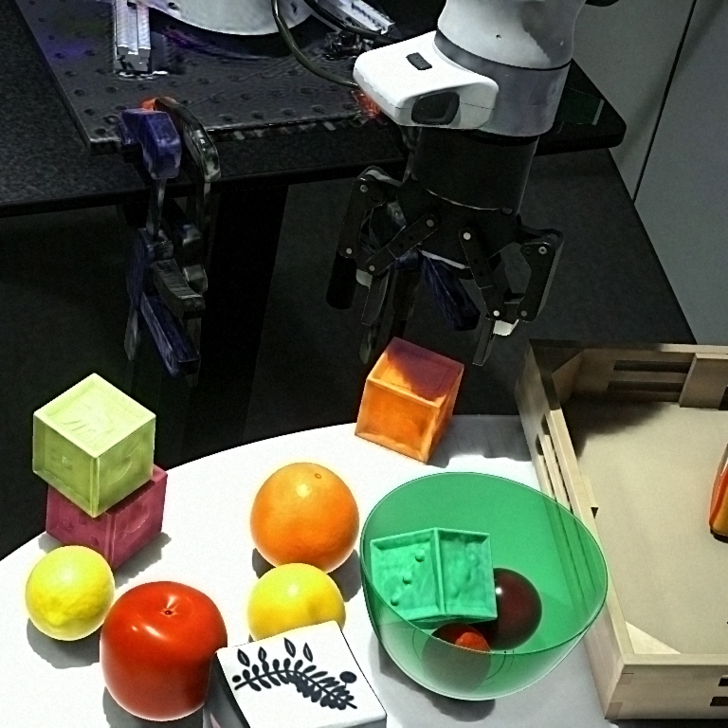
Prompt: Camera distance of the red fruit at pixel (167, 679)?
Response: 1.22 m

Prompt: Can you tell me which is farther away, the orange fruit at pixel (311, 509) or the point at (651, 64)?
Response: the point at (651, 64)

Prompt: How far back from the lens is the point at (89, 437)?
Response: 1.28 m

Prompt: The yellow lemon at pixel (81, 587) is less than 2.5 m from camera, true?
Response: yep

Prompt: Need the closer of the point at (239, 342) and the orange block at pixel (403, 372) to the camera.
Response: the orange block at pixel (403, 372)

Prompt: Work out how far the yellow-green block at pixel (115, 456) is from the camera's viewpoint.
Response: 1.29 m

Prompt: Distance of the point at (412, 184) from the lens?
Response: 1.39 m

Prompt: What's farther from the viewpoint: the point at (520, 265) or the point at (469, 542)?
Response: the point at (520, 265)

